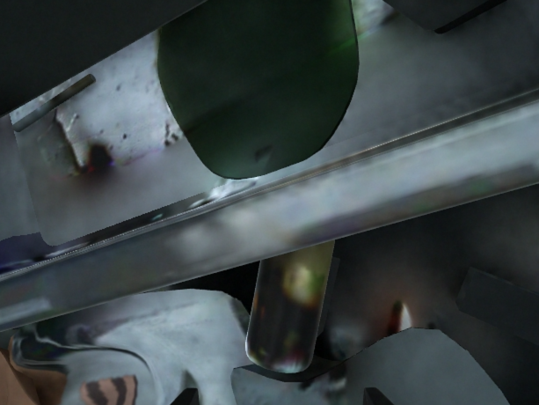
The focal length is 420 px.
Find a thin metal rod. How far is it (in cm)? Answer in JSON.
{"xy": [83, 84], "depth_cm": 24.2}
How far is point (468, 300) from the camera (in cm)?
15.7
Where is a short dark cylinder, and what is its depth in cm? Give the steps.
Position in the image: (296, 278)
Edges: (254, 295), (321, 308)
Apparent size = sqrt((321 - 254)^2 + (308 - 295)^2) = 68 px
True size ≈ 2.2 cm
Depth = focal length * true size / apparent size = 420 * 2.2 / 68 = 13.6 cm
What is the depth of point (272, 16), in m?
0.21
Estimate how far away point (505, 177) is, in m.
0.07
